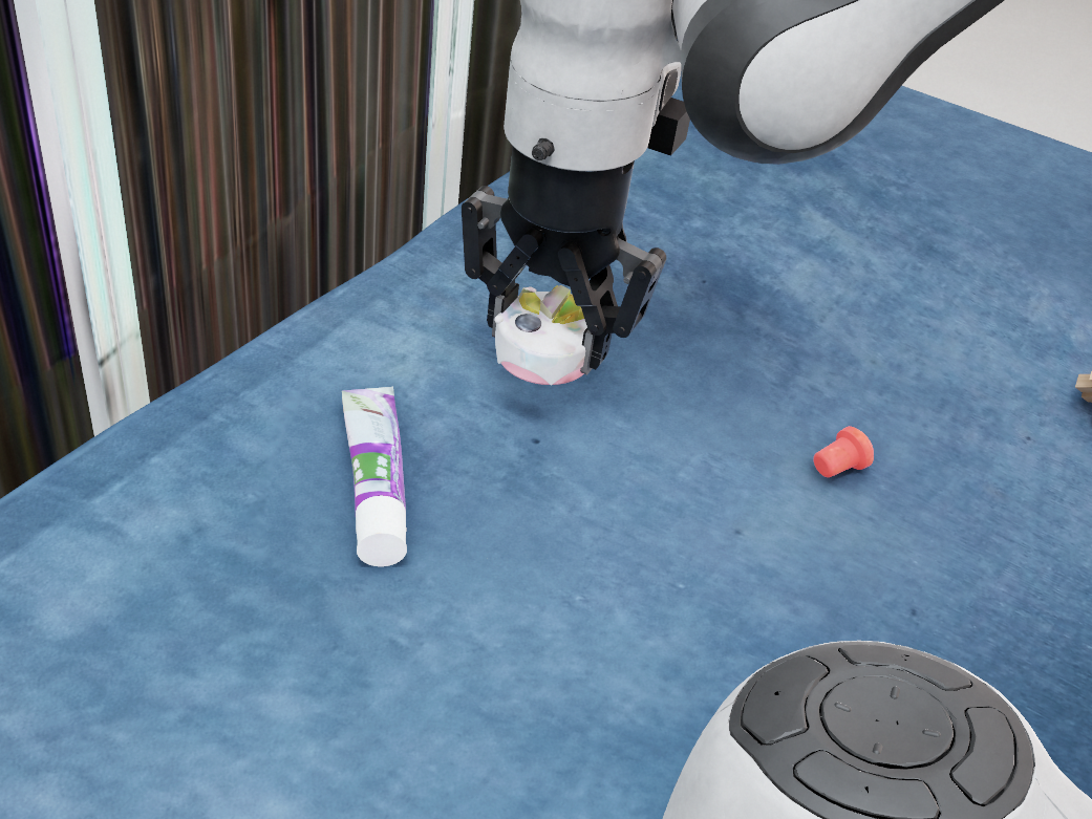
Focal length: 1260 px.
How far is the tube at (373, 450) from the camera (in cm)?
88.2
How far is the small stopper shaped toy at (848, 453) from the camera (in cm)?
85.4
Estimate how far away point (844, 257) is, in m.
1.080
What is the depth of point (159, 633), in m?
0.754
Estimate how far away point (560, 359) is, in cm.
83.9
